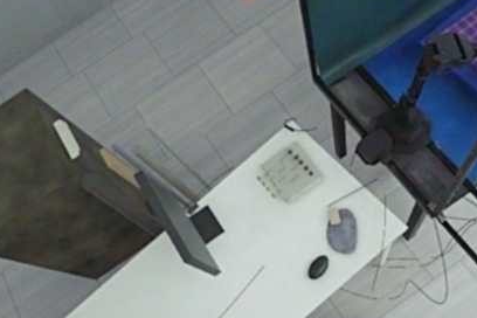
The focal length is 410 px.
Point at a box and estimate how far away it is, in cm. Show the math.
Pixel: (290, 170)
Opposite edges: (273, 184), (310, 158)
Size in the image = √((310 − 273)² + (184 − 158)²) = 45 px
Real size ≈ 17.7 cm
Distance from the camera = focal length × real size / size in the image = 410 × 17.7 / 45 = 161.3 cm
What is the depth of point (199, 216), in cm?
161.0
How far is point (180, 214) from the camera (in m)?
1.383
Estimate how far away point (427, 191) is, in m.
1.494
